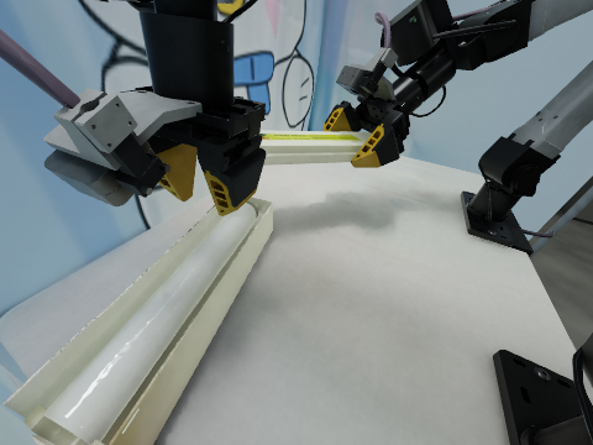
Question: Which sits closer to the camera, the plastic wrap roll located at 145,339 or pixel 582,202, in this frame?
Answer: plastic wrap roll located at 145,339

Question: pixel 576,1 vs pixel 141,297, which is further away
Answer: pixel 576,1

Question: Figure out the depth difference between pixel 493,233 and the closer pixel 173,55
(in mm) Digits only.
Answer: 365

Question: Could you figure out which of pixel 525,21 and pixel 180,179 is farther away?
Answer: pixel 525,21

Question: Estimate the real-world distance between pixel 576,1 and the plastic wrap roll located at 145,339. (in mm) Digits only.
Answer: 627

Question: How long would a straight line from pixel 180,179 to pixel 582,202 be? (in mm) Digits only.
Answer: 1146

